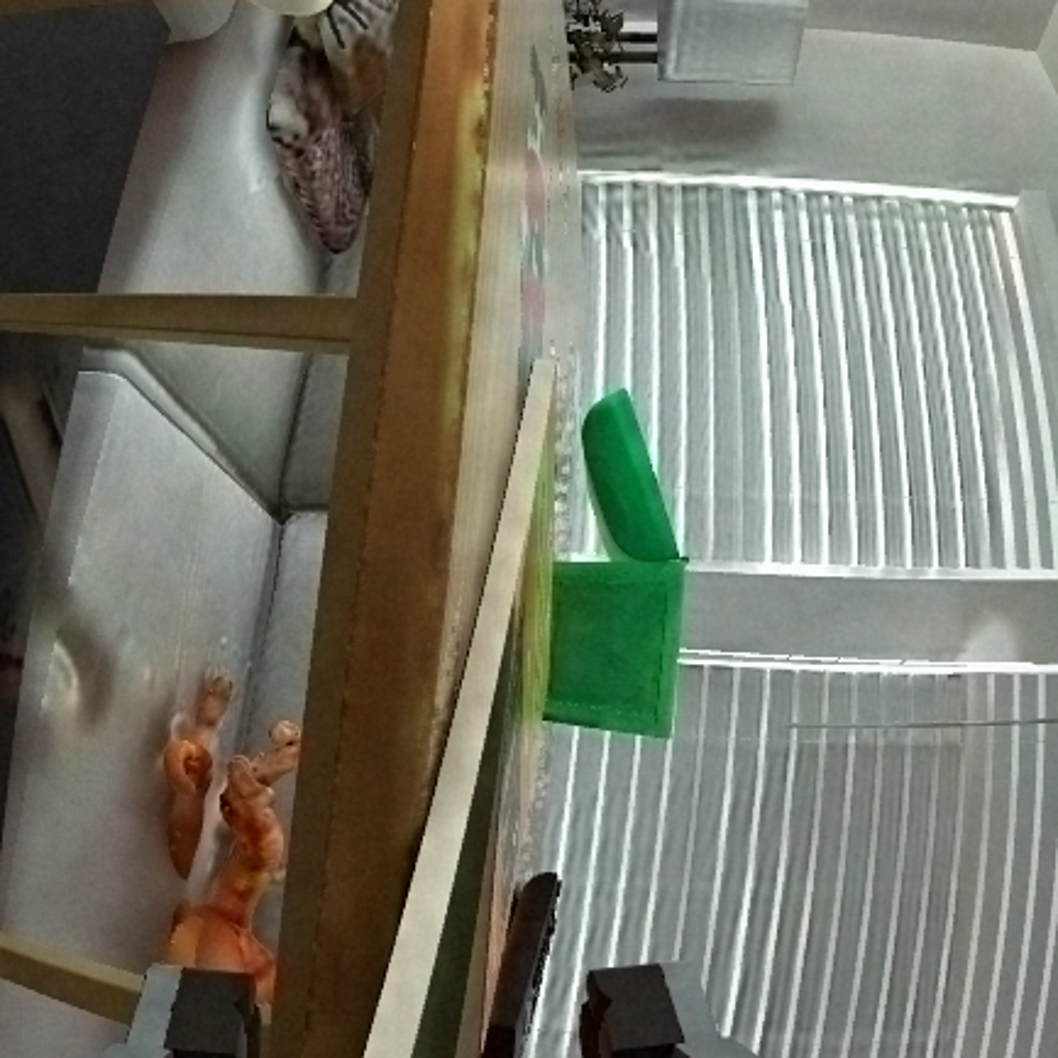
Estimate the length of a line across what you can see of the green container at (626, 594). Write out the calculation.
True span: about 14.0 cm
Edges: (604, 730), (635, 411)
Span in pixels = sqrt((635 - 604)^2 + (730 - 411)^2) = 321 px
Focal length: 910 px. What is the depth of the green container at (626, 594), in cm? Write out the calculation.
Distance = focal length * true span / span in pixels = 910 * 14.0 / 321 = 39.7 cm
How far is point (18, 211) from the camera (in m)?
0.748
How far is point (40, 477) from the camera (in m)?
0.806
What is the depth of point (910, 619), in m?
1.431
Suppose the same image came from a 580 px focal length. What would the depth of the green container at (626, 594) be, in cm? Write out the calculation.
Distance = focal length * true span / span in pixels = 580 * 14.0 / 321 = 25.3 cm
